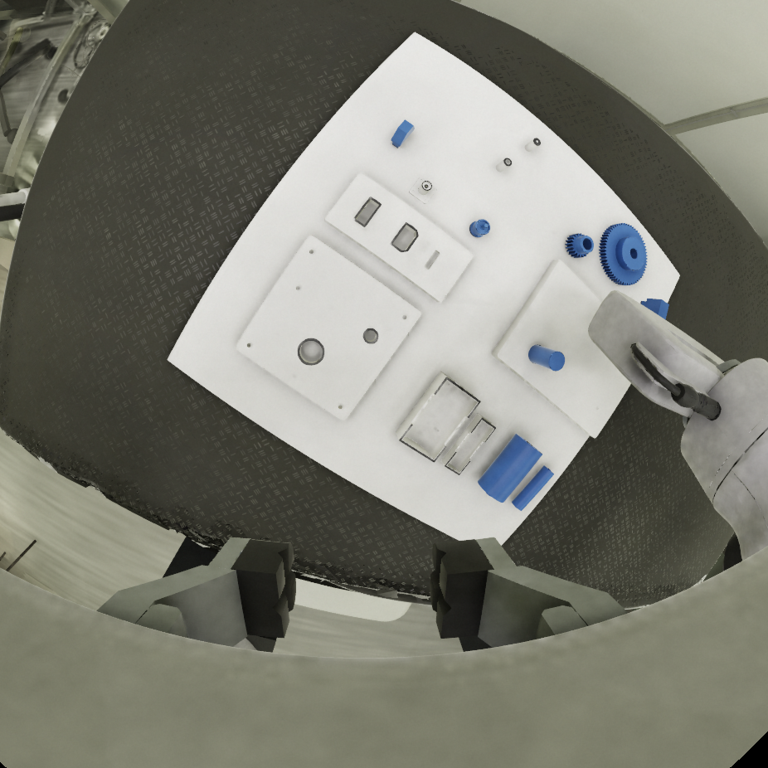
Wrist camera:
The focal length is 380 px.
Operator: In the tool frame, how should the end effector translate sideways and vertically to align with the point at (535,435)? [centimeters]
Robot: The sideways and vertical offset from the gripper's axis to the point at (535,435) is 16.4 cm to the right and 2.2 cm down.
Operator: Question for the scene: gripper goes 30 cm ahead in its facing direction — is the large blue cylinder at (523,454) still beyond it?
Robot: no
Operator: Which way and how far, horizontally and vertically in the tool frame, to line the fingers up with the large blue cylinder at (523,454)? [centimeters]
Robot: To center the large blue cylinder at (523,454) on the tool axis, the gripper moves 13.8 cm to the right and 3.3 cm down.
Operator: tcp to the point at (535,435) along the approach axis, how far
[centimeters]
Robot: Roughly 25.3 cm.
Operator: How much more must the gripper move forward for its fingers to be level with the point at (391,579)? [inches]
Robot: 11.4 in along the approach axis.
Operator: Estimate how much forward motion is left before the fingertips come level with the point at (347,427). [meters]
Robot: That'd be 0.239 m.
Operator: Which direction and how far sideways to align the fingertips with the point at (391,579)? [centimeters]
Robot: Roughly 2.9 cm to the right for the point at (391,579).
